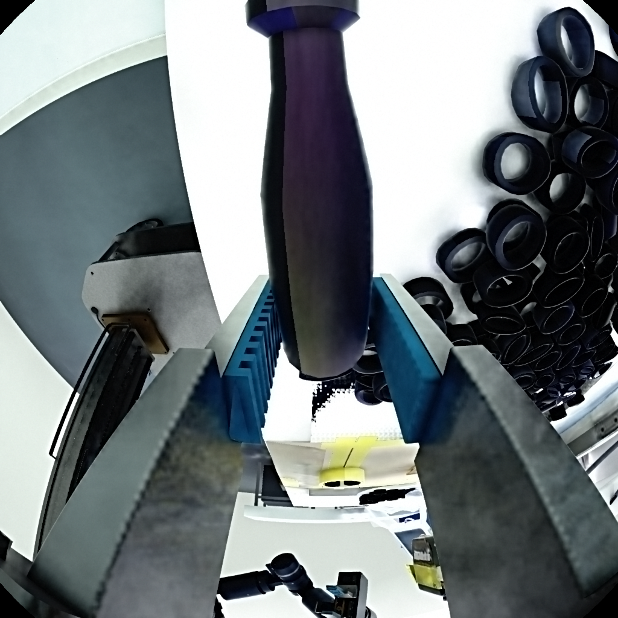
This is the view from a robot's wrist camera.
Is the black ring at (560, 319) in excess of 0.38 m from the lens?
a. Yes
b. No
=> b
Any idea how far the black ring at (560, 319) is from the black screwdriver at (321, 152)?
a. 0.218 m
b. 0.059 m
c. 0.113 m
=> a
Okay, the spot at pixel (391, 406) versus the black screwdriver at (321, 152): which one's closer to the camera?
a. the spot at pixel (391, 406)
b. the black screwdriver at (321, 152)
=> b
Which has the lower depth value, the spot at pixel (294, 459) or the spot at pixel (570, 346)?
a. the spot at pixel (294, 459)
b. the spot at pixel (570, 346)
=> b
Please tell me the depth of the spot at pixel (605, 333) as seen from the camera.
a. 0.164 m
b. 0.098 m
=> a
